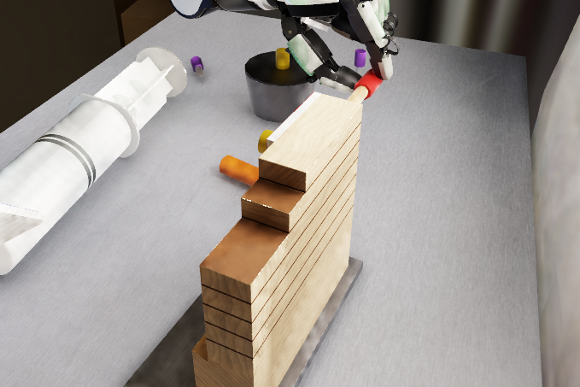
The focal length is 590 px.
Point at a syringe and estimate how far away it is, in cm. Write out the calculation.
Pixel: (84, 127)
Opposite edges: (51, 127), (98, 176)
Size in the image = sqrt((98 - 51)^2 + (176 - 127)^2) = 68 px
Actual size ≈ 6.6 cm
Depth = focal length * actual size / size in the image = 590 * 6.6 / 68 = 57.3 cm
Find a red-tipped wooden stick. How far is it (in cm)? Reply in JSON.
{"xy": [366, 83], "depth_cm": 60.7}
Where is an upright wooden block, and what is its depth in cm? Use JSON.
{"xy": [302, 280], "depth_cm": 40.9}
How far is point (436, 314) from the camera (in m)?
0.494
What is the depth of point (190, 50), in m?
0.907
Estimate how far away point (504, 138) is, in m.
0.735
